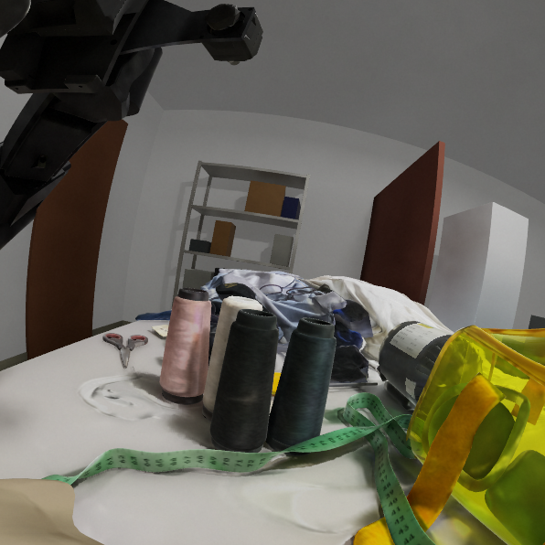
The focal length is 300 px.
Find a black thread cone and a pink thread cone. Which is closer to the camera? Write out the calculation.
Black thread cone: pixel (237, 406), depth ~ 22.4 cm
Pink thread cone: pixel (176, 375), depth ~ 29.1 cm
Compare the depths: 22.4 < 29.1
Closer: black thread cone
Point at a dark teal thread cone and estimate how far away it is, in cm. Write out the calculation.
Position in the image: (308, 339)
Edges: (279, 381), (328, 391)
Size in pixels = sqrt((328 - 279)**2 + (391 - 381)**2) = 50 px
Real size ~ 4.3 cm
Depth = focal length * real size / size in pixels = 300 * 4.3 / 50 = 25.8 cm
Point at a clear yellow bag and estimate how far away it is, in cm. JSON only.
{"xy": [518, 409], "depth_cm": 15.4}
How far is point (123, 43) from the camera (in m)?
0.097
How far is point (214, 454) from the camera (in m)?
0.198
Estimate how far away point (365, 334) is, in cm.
61.5
